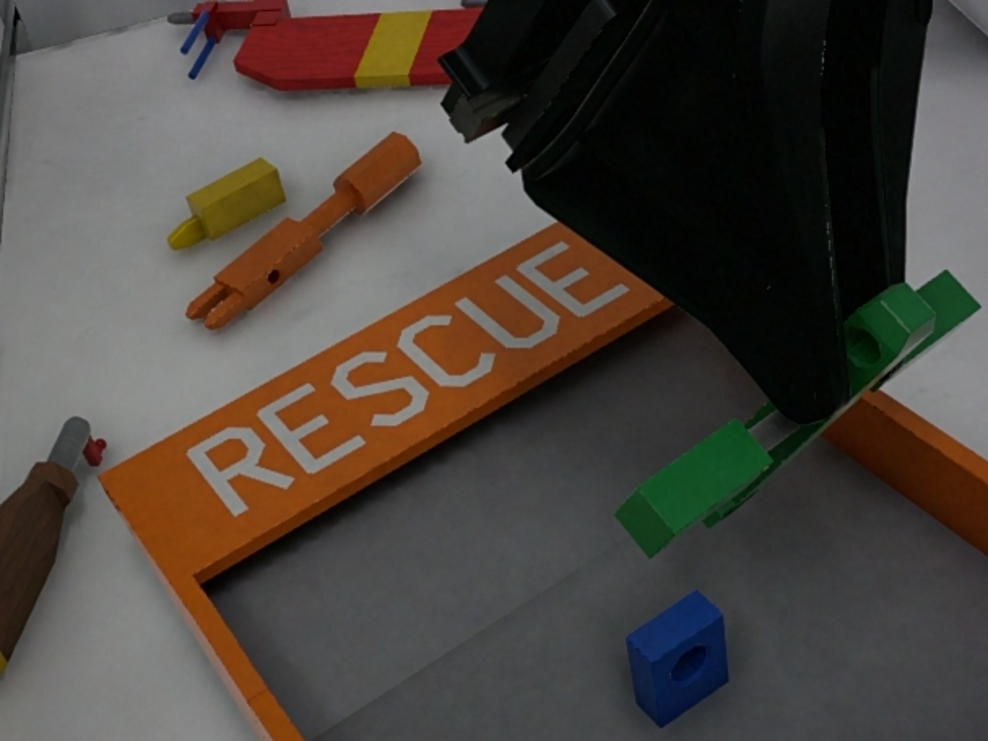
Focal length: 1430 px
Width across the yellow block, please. 0.020 m
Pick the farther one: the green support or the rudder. the rudder
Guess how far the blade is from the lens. 0.424 m
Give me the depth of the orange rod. 0.526 m
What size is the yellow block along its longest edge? 0.049 m
